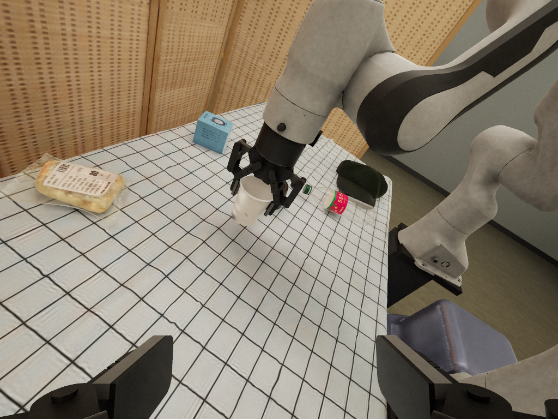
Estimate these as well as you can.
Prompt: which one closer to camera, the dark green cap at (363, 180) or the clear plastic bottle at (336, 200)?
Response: The clear plastic bottle.

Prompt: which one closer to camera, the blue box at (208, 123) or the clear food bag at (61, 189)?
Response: The clear food bag.

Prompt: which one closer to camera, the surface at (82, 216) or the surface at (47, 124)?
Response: The surface at (82, 216).

